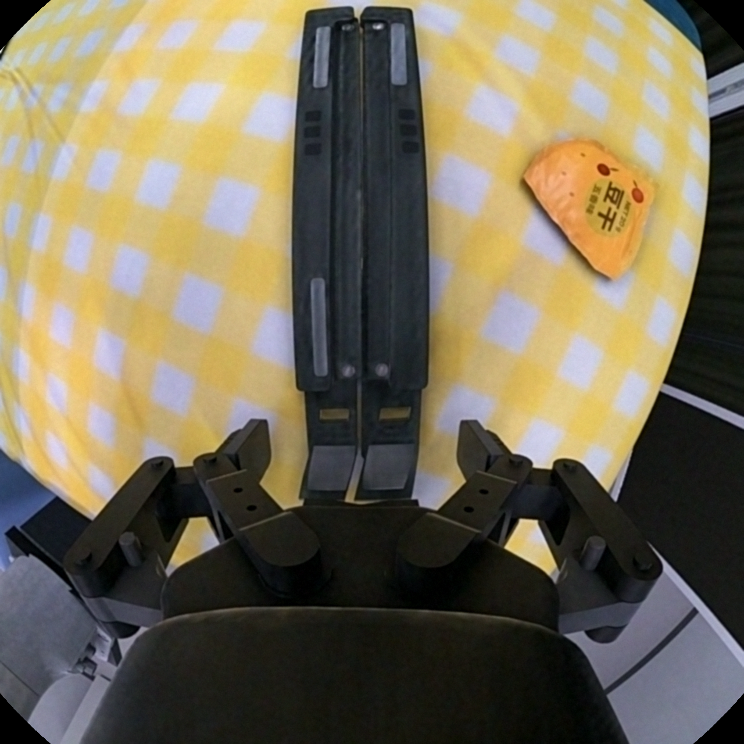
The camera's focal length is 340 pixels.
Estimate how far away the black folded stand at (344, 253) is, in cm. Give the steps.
True size ≈ 6.2 cm
Edge pixels: (291, 253), (428, 253)
Size in pixels = 428 − 291 = 137 px
Depth = focal length × true size / size in pixels = 340 × 6.2 / 137 = 15.4 cm
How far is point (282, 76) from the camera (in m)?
0.135
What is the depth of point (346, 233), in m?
0.147
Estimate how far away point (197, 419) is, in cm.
18.2
